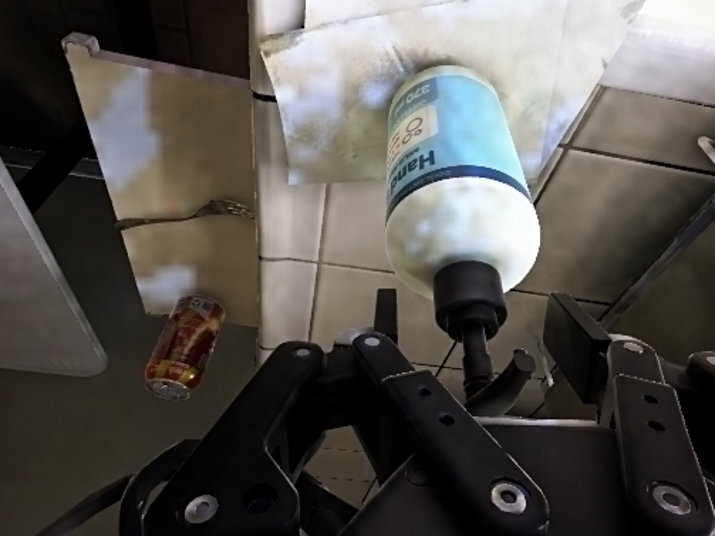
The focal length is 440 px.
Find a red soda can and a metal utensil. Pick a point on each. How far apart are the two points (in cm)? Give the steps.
Red soda can: at (202, 329), depth ≈ 55.5 cm
Metal utensil: at (218, 206), depth ≈ 47.2 cm
Offset in the image plane ≈ 16.0 cm
Depth offset = 55.5 - 47.2 = 8.3 cm
Distance = sqrt(offset in the image plane^2 + depth offset^2) = sqrt(16.0^2 + 8.3^2) = 18.0 cm
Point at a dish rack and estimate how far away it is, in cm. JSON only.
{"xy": [683, 314], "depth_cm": 26.5}
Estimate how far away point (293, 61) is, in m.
0.239
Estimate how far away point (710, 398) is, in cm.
11.0
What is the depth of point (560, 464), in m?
0.083
